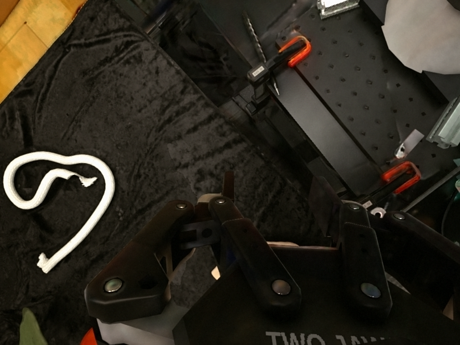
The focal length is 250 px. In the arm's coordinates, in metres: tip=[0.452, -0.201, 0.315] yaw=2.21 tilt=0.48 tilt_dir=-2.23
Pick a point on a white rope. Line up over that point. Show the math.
White rope: at (75, 159)
Where the gripper would land: (267, 185)
Error right in the picture ≈ -0.318 m
Error up in the picture ≈ 0.027 m
Picture right, in the arm's axes = (cos(yaw), sin(yaw)) = (cos(2.21), sin(2.21)) = (-0.597, 0.803)
Picture up, in the arm's axes = (-sin(yaw), cos(yaw)) = (-0.803, -0.597)
Move = error right × picture right + error up × picture up = -0.318 × (-0.597, 0.803) + 0.027 × (-0.803, -0.597) = (0.168, -0.271) m
Target = tip + move = (0.452, -0.201) + (0.168, -0.271) = (0.620, -0.472) m
Distance to move = √(0.168² + (-0.271)²) = 0.319 m
Lined up already (within 0.02 m)? 0.319 ≥ 0.02, so no
